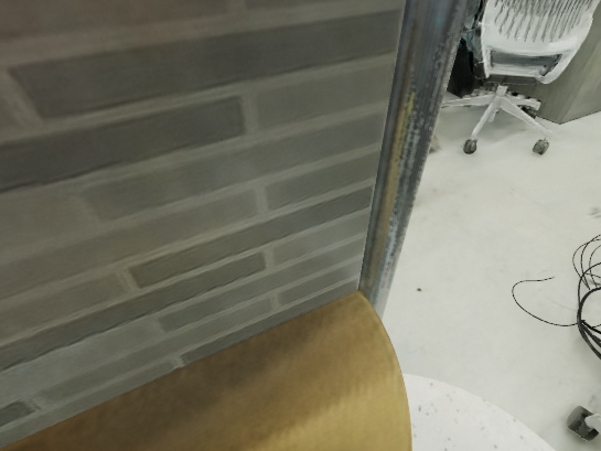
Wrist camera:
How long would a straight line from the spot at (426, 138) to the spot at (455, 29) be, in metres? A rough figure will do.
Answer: Somewhere around 0.04 m.
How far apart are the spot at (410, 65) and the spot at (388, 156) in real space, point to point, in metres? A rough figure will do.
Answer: Straight line: 0.04 m.
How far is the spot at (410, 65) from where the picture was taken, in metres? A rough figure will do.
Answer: It's 0.12 m away.
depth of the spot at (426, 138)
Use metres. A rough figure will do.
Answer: 0.14 m from the camera.
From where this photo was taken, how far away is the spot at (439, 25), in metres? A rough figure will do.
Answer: I'd say 0.12 m.
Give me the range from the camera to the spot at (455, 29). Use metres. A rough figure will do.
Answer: 0.12 m.
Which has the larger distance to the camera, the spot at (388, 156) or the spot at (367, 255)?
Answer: The spot at (367, 255) is the farther one.
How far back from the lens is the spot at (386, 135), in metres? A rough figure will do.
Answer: 0.14 m.
